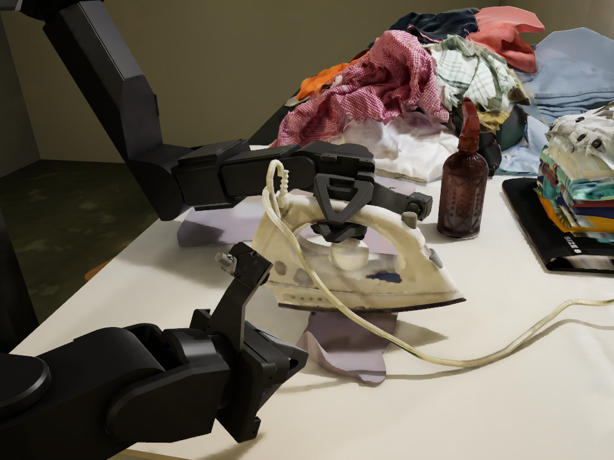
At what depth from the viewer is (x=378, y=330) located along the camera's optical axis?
0.509 m

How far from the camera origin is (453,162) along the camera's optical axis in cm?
75.9

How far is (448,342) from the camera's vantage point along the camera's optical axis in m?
0.567

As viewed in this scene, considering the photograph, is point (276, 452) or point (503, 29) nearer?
point (276, 452)

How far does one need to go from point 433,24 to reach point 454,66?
226 millimetres

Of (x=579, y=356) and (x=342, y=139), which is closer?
(x=579, y=356)

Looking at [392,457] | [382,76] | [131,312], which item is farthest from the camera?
[382,76]

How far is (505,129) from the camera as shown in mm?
1105

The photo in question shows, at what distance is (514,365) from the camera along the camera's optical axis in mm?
531

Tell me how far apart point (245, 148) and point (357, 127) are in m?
0.388

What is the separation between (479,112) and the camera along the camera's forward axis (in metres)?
1.016

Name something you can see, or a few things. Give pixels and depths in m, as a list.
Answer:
- cream iron cord (268, 205): 0.487 m
- dark brown spray bottle (463, 193): 0.761 m
- folded mint shirt (580, 187): 0.689 m
- pink gingham shirt (373, 79): 1.081 m

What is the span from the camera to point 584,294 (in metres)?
0.650

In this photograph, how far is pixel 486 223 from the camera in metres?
0.851

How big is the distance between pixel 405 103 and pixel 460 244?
37.4cm

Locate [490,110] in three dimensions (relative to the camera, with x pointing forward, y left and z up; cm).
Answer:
(101.1, -38.7, 25.2)

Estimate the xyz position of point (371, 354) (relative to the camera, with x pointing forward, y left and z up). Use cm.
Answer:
(54.5, -7.3, -14.1)

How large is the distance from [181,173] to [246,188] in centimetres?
11.0
